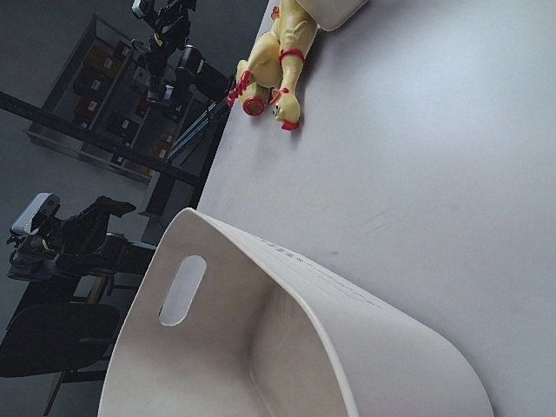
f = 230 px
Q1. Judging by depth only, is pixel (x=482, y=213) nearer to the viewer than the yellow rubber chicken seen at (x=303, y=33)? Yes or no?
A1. yes

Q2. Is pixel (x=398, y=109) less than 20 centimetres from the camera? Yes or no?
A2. no

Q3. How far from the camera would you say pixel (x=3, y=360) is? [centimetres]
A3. It's 149.3 centimetres away.

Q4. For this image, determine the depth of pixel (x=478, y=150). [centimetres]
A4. Roughly 17.3 centimetres from the viewpoint.

